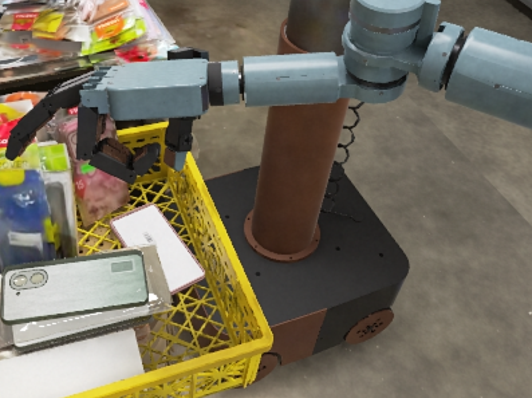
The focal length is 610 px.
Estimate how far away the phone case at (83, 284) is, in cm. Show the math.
Actual size ≈ 17.3 cm
Edge pixels: (1, 296), (145, 275)
Size in pixels = √((145 − 1)² + (296 − 275)²) = 146 px
Depth = focal length × actual size / size in pixels = 610 × 17.3 / 146 = 72.3 cm
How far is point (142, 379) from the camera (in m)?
0.679
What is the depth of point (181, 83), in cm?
53.7
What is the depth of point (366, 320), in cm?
153.9
